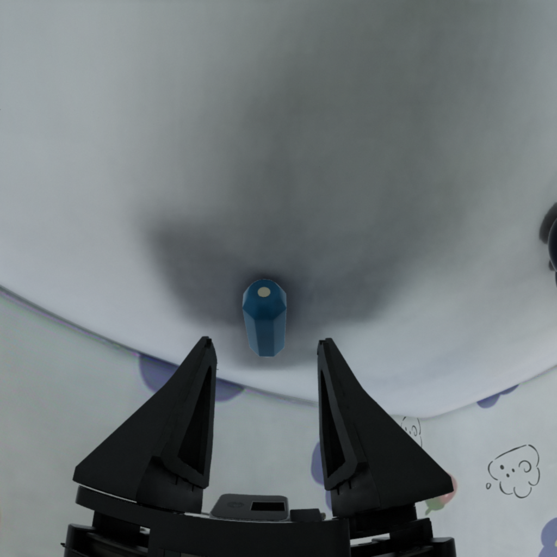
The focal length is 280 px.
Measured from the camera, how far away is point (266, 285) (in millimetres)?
119

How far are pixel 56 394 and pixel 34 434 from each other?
0.109 feet

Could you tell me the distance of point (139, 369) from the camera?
7.40 inches

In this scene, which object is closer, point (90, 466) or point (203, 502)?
point (90, 466)

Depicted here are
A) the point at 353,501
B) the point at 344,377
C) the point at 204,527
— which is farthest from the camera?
the point at 344,377

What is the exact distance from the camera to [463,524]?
0.29m

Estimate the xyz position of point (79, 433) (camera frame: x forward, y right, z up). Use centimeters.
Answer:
(13.4, -13.0, -10.1)

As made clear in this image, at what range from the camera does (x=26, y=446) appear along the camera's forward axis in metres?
0.10

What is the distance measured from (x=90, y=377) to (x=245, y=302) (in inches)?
5.39

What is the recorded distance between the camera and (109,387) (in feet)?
0.54

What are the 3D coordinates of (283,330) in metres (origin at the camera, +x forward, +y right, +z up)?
(0.132, 0.002, -0.025)

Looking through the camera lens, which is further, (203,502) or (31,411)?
(203,502)

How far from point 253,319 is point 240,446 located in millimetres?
159

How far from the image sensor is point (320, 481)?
9.50 inches

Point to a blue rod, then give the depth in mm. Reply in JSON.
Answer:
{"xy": [272, 322], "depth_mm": 118}

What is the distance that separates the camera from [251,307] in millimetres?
115

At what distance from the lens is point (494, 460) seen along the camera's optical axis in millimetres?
316

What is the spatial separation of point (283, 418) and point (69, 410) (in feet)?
0.62
